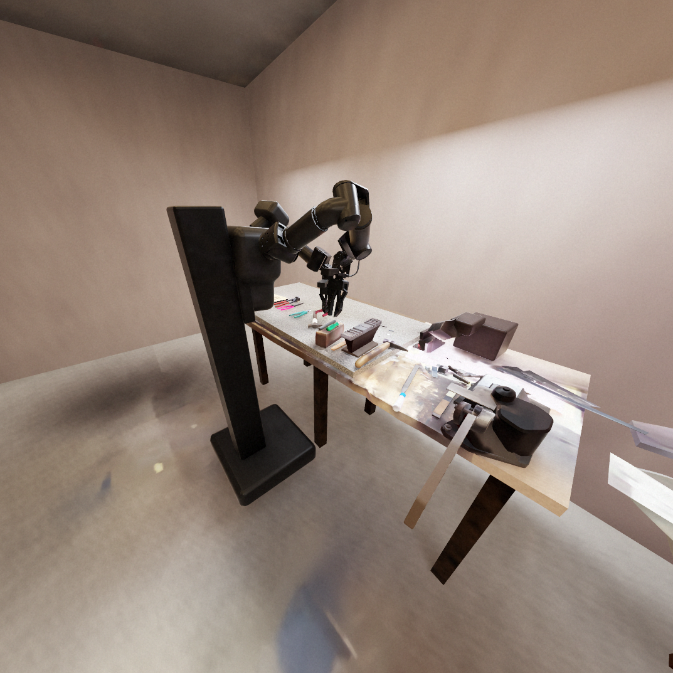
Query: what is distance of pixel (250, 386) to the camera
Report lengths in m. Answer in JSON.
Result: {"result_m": 1.260}
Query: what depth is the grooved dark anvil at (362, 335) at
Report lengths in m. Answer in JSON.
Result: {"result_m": 1.152}
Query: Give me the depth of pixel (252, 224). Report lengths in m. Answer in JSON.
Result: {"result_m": 1.055}
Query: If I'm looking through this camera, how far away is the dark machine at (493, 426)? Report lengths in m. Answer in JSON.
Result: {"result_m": 0.727}
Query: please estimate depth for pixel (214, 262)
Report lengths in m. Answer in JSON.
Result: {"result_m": 0.935}
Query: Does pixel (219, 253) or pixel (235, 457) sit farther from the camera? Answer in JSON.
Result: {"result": "pixel (235, 457)"}
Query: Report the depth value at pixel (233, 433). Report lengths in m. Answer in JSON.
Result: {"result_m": 1.307}
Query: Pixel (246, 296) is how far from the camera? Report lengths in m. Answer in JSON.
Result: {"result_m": 1.056}
